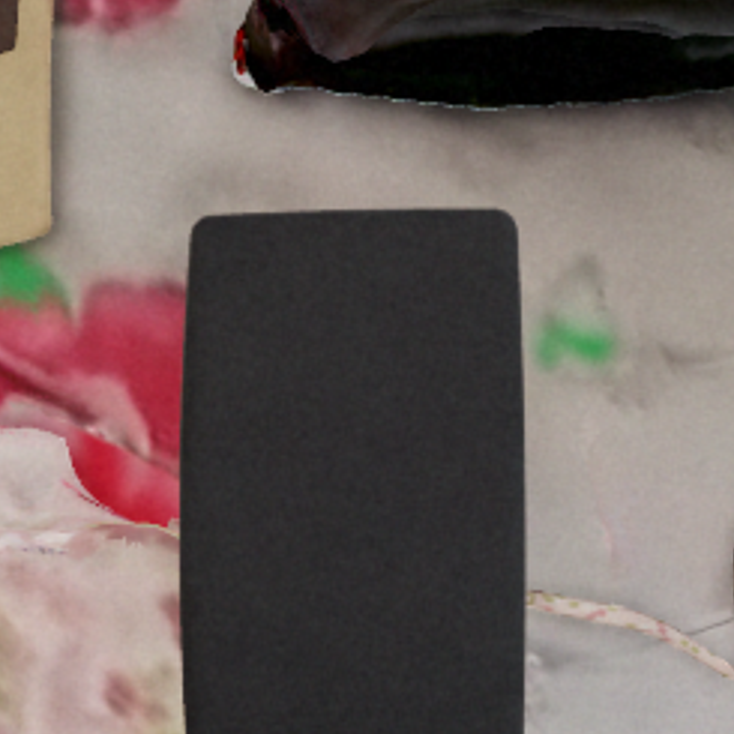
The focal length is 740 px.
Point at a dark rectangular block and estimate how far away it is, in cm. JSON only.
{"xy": [319, 483], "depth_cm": 14.4}
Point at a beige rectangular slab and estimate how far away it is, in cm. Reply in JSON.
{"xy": [1, 112], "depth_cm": 28.7}
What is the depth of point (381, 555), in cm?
14.2
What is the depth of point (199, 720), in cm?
13.8
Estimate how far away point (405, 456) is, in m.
0.145
